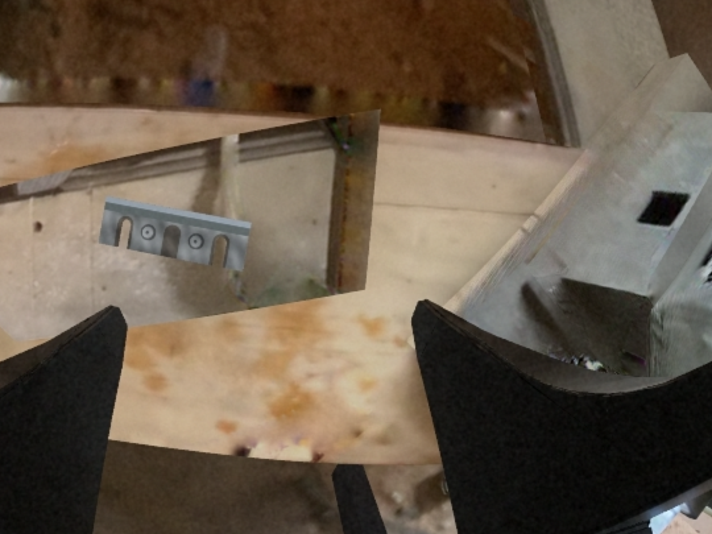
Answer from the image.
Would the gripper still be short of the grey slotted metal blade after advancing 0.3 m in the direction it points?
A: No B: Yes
A
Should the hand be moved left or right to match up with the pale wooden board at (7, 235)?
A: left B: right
A
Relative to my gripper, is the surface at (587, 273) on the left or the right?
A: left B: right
B
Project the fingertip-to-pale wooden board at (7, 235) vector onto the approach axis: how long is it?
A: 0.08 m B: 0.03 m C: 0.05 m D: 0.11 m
D
